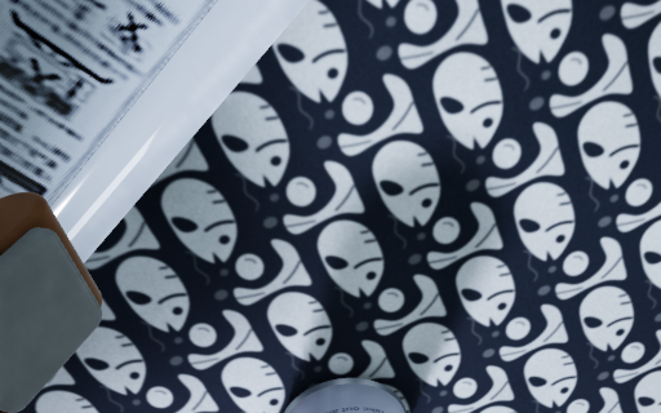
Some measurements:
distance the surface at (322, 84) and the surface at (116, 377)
171 mm
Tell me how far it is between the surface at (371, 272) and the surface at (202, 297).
76 mm
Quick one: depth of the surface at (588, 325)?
366 mm
